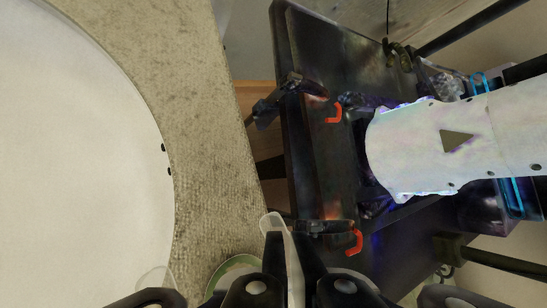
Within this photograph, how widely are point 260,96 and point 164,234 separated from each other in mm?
1228

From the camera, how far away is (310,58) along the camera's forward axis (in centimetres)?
32.1

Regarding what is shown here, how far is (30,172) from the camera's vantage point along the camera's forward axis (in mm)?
232

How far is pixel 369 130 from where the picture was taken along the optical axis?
1.041ft

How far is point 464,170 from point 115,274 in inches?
18.45

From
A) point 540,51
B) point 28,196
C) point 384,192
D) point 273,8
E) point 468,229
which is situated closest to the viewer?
point 28,196

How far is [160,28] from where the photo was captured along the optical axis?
0.21m

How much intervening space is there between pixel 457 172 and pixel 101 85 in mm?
483

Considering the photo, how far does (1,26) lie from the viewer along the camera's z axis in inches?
7.63

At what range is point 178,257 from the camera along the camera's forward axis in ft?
0.60

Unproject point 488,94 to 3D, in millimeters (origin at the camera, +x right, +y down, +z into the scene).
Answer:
(261, -72, 216)

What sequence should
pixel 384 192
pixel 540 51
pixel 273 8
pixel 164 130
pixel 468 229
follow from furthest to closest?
pixel 540 51 → pixel 468 229 → pixel 384 192 → pixel 273 8 → pixel 164 130

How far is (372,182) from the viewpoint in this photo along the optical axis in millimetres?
316

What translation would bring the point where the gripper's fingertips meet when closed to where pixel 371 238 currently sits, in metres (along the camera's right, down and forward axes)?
(0.182, 0.117, 0.261)

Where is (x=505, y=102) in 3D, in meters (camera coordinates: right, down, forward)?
(0.252, -0.056, 0.194)

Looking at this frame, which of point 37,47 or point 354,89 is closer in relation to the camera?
point 37,47

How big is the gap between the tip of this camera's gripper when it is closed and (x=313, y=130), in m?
0.24

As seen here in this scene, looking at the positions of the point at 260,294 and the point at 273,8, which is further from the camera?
the point at 273,8

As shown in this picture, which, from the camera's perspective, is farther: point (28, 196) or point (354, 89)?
point (354, 89)

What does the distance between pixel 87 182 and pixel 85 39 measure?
18.3 centimetres

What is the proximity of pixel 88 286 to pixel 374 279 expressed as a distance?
0.43 m

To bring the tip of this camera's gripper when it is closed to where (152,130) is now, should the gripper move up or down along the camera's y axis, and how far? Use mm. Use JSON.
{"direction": "up", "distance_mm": 77}

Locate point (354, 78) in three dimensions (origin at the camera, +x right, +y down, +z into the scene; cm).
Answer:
(17.2, -16.1, 37.8)

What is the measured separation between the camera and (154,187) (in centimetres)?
24.9

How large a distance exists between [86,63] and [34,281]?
0.898 feet

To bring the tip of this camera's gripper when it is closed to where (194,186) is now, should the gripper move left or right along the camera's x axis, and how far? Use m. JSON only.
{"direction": "left", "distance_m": 0.096}

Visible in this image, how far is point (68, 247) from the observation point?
233 millimetres
